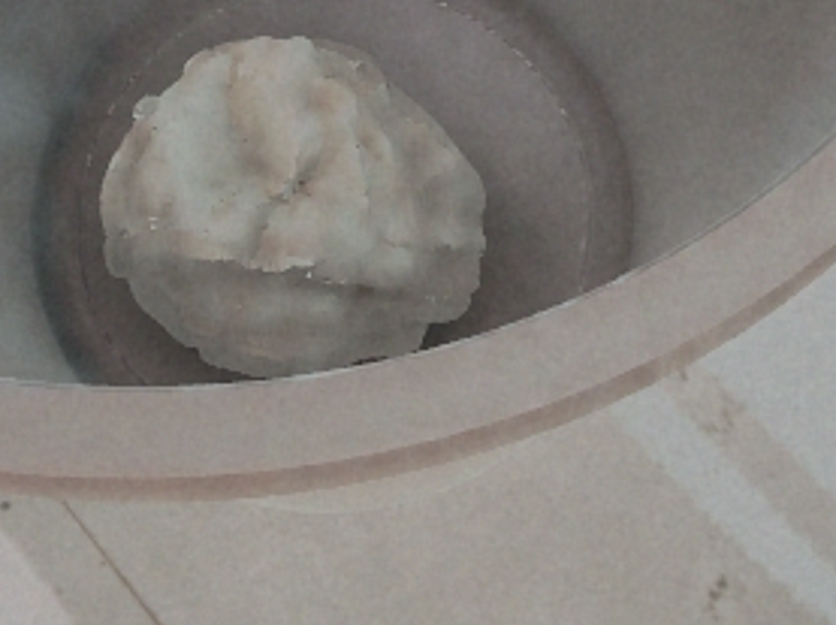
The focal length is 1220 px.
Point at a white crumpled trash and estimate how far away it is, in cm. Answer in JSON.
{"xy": [236, 218], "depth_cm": 27.0}
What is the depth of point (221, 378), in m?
0.354
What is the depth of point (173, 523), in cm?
65.5
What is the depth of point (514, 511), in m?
0.661
